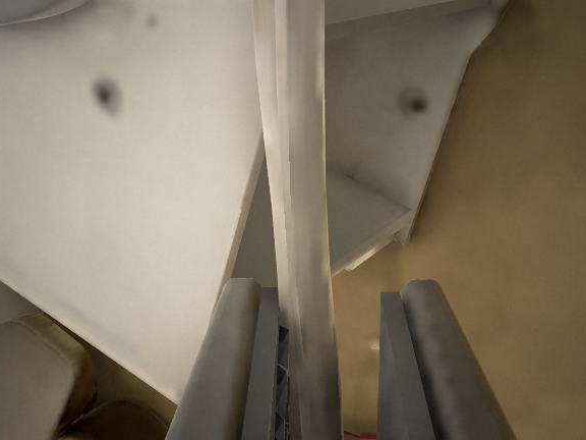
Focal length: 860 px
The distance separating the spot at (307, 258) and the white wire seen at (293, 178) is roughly 0.3 inches.
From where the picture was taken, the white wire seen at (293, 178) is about 3.2 inches away.
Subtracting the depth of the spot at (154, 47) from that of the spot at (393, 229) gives 3.8 inches.
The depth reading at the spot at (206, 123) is 5.6 inches.
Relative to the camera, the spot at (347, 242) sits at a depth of 8.6 inches.
